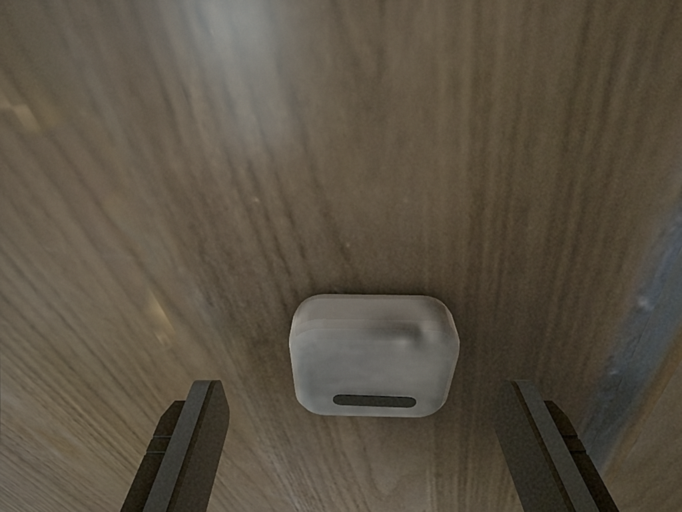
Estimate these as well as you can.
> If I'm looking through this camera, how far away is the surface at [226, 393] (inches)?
~6.2 inches.
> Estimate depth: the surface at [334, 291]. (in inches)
~4.8 inches.
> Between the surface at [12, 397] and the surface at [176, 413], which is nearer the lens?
The surface at [176, 413].
